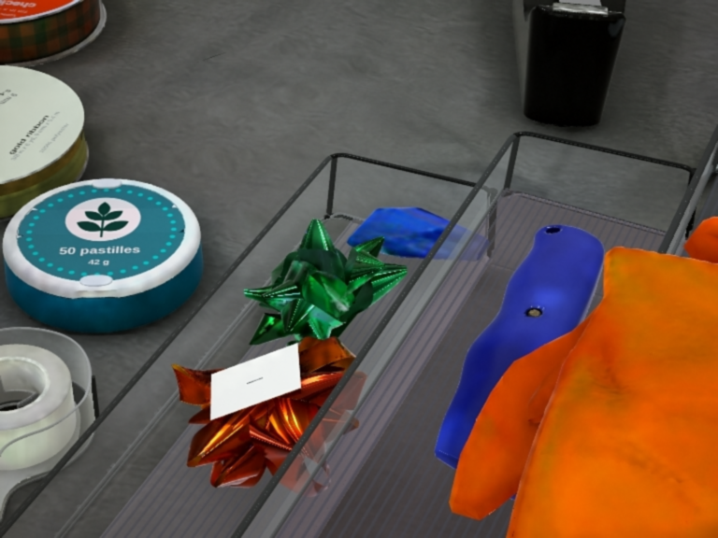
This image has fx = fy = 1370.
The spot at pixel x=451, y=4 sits 76 centimeters from the camera.
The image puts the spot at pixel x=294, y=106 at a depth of 67 centimeters.
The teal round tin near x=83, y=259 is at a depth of 53 centimeters.
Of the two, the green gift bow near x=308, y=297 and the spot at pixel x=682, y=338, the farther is the green gift bow near x=308, y=297.
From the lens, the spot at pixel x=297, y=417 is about 44 centimeters away.
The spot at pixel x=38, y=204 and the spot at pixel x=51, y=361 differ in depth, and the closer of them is the spot at pixel x=51, y=361.
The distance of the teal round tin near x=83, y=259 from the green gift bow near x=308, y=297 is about 10 centimeters.
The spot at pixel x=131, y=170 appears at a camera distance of 62 centimeters.
